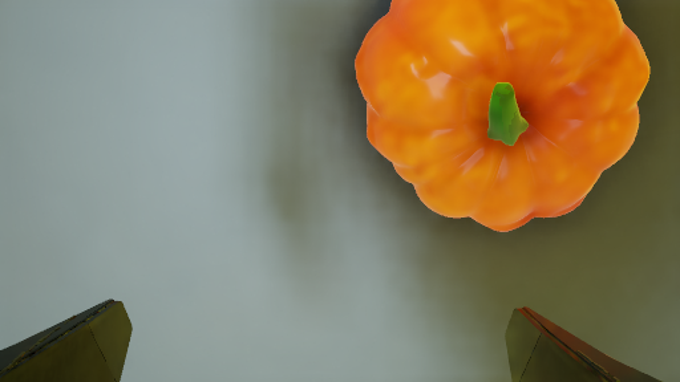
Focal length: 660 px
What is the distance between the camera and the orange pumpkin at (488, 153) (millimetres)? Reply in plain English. It's about 177 millimetres away.
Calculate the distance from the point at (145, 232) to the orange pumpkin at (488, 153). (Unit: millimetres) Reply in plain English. About 129 millimetres, straight-line.
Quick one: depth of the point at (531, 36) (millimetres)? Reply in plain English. Maybe 161 millimetres.
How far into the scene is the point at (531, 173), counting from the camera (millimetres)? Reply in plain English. 179 millimetres or so.
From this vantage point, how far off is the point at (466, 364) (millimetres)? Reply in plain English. I'd estimate 261 millimetres.
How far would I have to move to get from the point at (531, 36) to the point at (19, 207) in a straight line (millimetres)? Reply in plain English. I get 183 millimetres.
